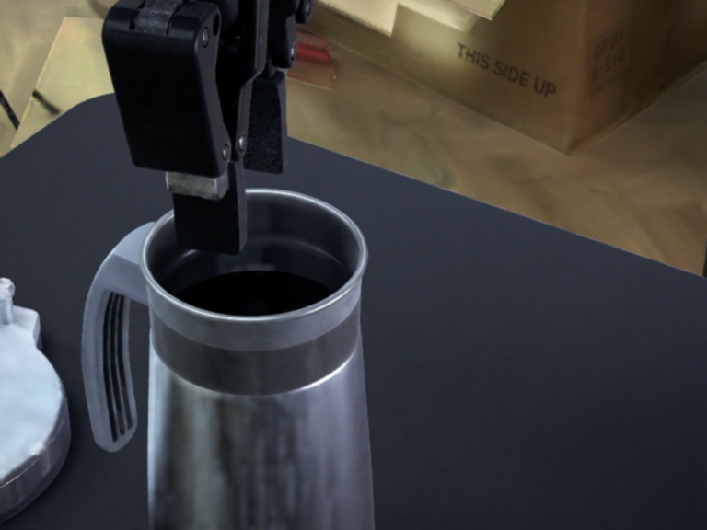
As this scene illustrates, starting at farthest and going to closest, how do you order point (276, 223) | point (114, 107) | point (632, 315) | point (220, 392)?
point (114, 107)
point (632, 315)
point (276, 223)
point (220, 392)

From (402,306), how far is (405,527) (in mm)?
174

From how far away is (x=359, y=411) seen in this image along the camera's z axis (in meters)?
0.691

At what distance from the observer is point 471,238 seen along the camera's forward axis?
42.04 inches

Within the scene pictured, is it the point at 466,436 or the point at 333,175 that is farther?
the point at 333,175

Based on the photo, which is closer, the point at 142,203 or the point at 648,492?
the point at 648,492

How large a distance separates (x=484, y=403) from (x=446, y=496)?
74 mm

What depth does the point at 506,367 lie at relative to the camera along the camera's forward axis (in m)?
0.972

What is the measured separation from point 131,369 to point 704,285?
0.328 m

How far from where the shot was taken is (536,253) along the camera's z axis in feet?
3.465

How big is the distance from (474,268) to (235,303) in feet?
1.113

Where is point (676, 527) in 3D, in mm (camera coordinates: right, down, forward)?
(156, 127, 875)

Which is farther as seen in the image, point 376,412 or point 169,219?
point 376,412

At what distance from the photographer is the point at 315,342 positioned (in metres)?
0.648

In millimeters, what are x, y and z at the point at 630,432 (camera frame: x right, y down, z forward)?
(142, 86, 930)

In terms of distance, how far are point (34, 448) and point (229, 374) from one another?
0.867 feet

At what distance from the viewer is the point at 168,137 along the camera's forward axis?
1.696ft

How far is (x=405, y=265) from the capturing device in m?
1.046

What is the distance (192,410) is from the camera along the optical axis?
664 millimetres

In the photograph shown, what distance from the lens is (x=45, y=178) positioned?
1.115 metres

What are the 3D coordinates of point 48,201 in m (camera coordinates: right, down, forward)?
(-0.184, -0.039, 1.096)

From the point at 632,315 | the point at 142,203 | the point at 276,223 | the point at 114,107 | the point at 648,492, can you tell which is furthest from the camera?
the point at 114,107

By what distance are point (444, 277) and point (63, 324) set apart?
0.216 metres
